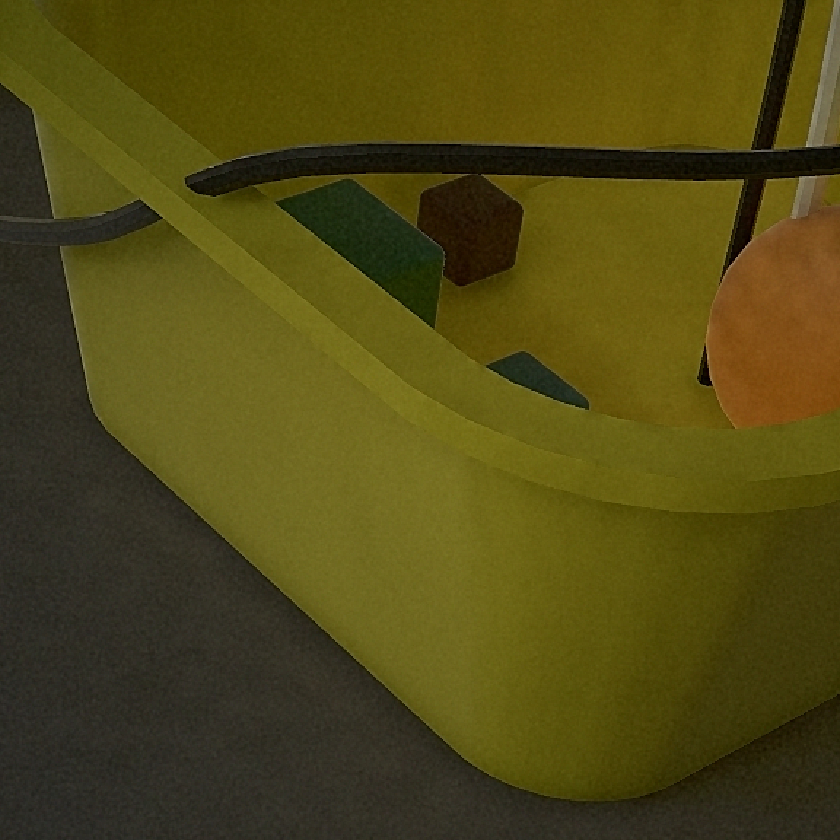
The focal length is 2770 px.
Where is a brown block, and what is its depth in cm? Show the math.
Position in the image: (470, 219)
Edge pixels: (455, 179), (491, 277)
Apparent span = √((491 - 455)² + (277 - 179)²) = 104 px
Physical span ≈ 3.6 cm
Distance from the camera = focal length · physical span / apparent span = 2770 · 3.6 / 104 = 95.9 cm
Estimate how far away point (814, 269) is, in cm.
84.8
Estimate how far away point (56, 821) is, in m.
0.737
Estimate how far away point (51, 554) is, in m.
0.823
